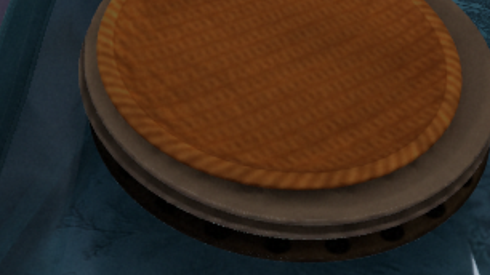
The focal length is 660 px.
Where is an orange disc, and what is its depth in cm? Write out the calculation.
Position in the image: (377, 71)
Endpoints: (97, 33), (460, 94)
Apparent size = sqrt((460 - 97)**2 + (94 - 33)**2) = 368 px
Physical size ~ 17.4 cm
Distance = focal length * physical size / apparent size = 660 * 17.4 / 368 = 31.2 cm
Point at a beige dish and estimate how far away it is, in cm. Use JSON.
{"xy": [476, 99], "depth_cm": 31.4}
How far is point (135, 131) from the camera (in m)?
0.27
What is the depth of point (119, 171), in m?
0.28
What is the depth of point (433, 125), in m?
0.30
